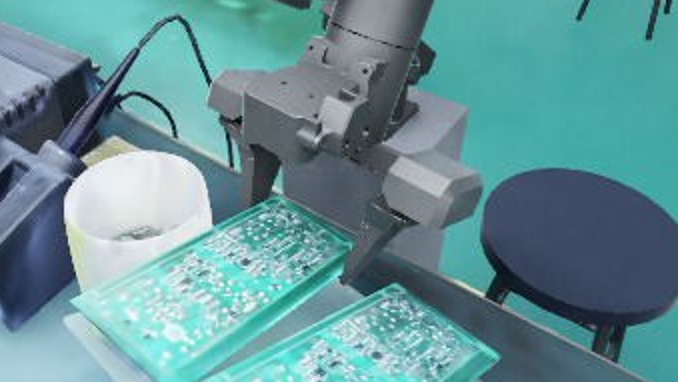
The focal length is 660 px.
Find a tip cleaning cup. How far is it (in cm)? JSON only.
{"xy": [119, 191], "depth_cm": 49.4}
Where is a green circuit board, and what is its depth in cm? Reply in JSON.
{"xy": [217, 295], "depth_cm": 38.3}
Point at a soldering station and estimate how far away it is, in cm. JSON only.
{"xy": [1, 87], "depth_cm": 53.4}
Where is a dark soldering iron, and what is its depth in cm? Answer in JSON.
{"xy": [77, 127], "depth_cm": 51.1}
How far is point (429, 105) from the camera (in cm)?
68.9
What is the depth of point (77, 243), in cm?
42.1
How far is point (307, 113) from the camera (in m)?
0.346
